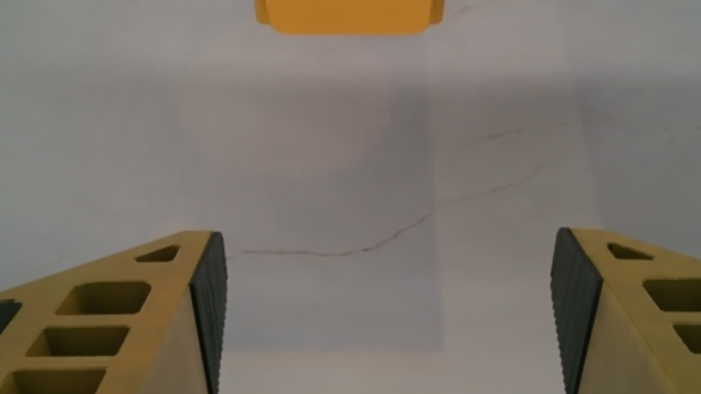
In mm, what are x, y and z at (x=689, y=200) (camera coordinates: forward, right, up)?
(275, 99, -1)

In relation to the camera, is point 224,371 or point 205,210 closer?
point 205,210

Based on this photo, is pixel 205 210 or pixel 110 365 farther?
pixel 205 210

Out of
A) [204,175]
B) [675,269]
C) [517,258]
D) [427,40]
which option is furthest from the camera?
[517,258]

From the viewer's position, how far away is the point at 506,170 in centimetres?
26.3

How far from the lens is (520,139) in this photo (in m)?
0.251

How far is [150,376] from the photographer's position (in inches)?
4.24

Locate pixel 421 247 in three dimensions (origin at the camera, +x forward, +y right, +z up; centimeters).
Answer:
(29.6, 2.2, -1.6)

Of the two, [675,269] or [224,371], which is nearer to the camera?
[675,269]

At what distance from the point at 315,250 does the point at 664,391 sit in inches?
7.80

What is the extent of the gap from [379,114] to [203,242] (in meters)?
0.110

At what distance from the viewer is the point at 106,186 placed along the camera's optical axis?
0.880ft

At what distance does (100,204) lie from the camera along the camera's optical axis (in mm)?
276

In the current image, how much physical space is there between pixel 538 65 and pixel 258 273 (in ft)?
0.408

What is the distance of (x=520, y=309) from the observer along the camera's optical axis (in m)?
0.331

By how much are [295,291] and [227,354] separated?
5.6 cm

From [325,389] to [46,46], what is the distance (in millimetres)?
209

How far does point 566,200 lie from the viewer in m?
0.275

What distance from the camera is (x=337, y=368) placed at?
1.214 feet

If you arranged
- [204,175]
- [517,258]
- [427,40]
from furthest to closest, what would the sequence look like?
[517,258]
[204,175]
[427,40]

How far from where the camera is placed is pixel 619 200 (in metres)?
0.275

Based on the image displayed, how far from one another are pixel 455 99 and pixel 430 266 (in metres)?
0.082

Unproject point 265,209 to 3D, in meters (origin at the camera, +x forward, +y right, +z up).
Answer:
(0.278, -0.025, -0.004)
